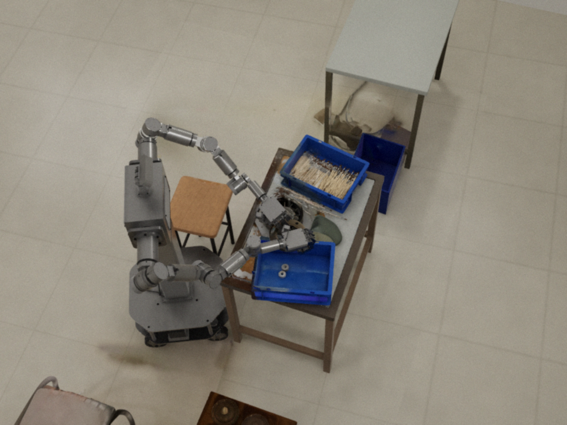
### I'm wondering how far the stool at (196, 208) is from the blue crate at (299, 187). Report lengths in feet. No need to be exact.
2 ft

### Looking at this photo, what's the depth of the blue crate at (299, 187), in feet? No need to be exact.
13 ft

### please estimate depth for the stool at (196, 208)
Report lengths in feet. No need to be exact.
14 ft

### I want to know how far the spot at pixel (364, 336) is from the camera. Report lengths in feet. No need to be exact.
14 ft

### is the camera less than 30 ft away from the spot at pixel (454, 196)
Yes

